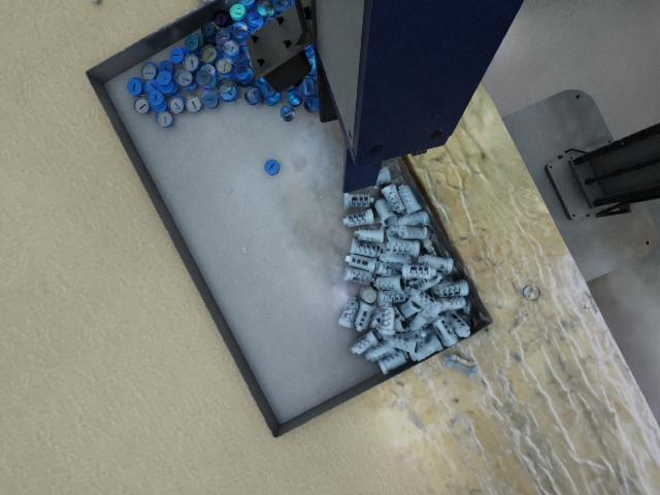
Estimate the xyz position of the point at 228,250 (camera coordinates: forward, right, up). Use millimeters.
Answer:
(369, -118, -3)

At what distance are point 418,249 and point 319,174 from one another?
0.457 feet

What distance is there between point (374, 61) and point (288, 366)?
33.6 centimetres

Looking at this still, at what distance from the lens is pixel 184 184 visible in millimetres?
373

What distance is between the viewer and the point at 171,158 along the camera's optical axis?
1.228 ft

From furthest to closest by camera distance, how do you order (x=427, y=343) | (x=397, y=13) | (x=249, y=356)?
(x=249, y=356) > (x=427, y=343) > (x=397, y=13)

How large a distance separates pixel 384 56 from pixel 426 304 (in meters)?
0.263

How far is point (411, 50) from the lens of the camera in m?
0.090

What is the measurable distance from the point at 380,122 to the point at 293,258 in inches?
10.31

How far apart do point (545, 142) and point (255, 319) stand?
95.3 centimetres

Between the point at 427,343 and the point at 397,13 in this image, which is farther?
the point at 427,343

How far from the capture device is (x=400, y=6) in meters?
0.078

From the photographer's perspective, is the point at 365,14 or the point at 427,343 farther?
the point at 427,343

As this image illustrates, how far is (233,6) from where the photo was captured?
1.168ft

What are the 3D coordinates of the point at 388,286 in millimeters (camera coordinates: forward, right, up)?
(340, 62, -41)

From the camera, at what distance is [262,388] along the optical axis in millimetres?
363

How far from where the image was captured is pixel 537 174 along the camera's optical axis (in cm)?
89.8

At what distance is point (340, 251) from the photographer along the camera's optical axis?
0.363 meters

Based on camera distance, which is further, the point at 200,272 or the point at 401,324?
the point at 200,272

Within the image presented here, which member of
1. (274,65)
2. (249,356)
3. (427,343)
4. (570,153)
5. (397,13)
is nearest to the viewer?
(397,13)

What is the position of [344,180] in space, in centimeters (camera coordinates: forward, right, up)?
(23.1, 1.1, 4.8)

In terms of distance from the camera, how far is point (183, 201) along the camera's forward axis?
372mm

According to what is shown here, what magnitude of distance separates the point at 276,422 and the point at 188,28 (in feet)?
1.517
